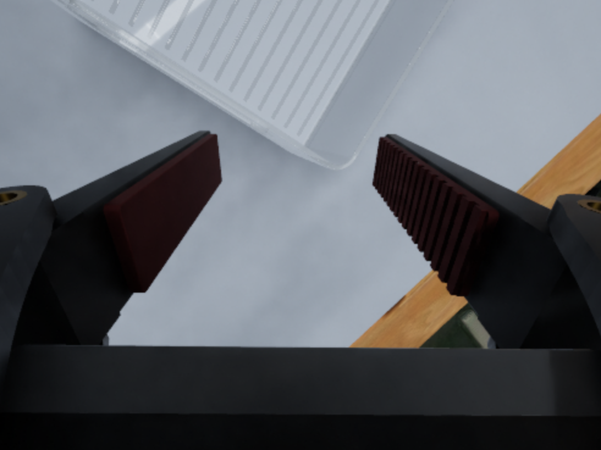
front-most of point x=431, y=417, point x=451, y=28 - point x=431, y=417
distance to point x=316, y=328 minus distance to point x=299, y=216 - 37 mm
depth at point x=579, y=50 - 214 mm
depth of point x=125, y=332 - 198 mm
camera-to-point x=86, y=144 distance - 155 mm
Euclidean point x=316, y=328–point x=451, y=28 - 252 mm
